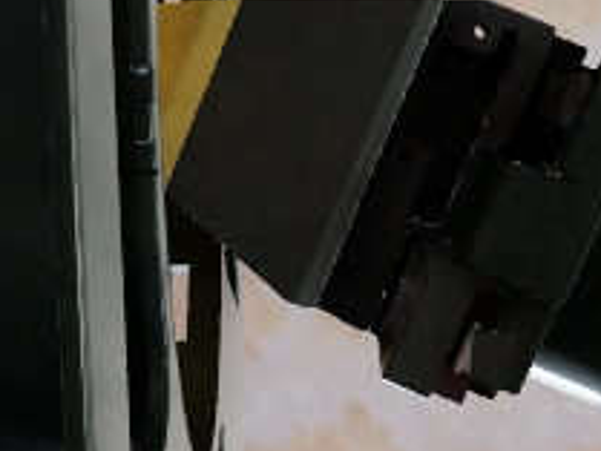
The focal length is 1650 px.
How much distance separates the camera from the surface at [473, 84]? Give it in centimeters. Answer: Approx. 30.5 cm.
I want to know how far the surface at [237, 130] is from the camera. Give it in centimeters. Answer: Approx. 29.5 cm.
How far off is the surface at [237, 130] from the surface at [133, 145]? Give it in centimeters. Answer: Approx. 9.0 cm.
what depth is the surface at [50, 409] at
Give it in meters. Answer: Approx. 0.225 m.
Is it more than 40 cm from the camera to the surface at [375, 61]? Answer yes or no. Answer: No.
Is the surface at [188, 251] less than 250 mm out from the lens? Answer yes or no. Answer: No.
